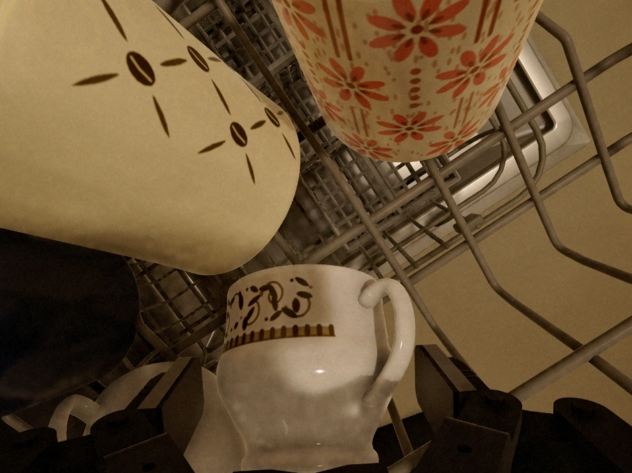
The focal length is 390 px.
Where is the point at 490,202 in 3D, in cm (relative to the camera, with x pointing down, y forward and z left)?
(-4.6, 53.4, -23.7)

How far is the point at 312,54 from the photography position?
0.364 ft

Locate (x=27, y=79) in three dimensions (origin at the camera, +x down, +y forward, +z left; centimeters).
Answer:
(-3.1, 7.7, 5.6)

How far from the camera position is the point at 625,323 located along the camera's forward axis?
13.2cm

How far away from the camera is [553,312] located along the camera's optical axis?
27.89 inches

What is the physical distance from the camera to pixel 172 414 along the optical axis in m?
0.111

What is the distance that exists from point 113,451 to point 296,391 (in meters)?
0.052

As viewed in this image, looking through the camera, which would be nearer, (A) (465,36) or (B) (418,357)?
(A) (465,36)

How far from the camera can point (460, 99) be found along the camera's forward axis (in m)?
0.122

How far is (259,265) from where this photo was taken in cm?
54.9

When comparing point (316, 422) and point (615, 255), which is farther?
point (615, 255)

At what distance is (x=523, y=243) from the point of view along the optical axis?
69.3 cm

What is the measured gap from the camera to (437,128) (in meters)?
0.136

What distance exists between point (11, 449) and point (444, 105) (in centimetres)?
14.2

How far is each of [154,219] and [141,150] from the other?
0.022m

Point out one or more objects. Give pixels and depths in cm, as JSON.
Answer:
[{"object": "white cup", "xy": [308, 365], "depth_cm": 12.0}, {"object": "dishwasher rack", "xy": [537, 385], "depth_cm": 13.3}]

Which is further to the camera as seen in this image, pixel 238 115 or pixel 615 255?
pixel 615 255
